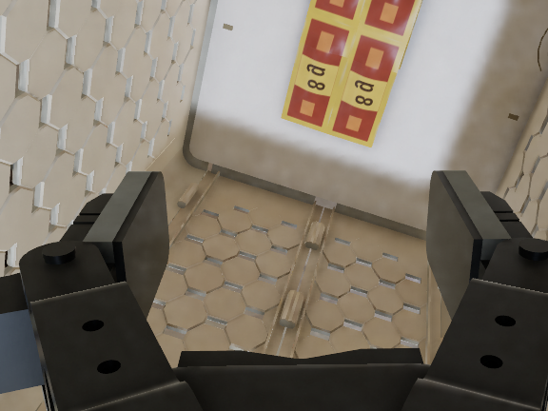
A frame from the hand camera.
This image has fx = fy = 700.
Which is closer to your fingertips, the point at <14, 182> or the point at <170, 138>? Tell me briefly.
The nearer one: the point at <14, 182>.

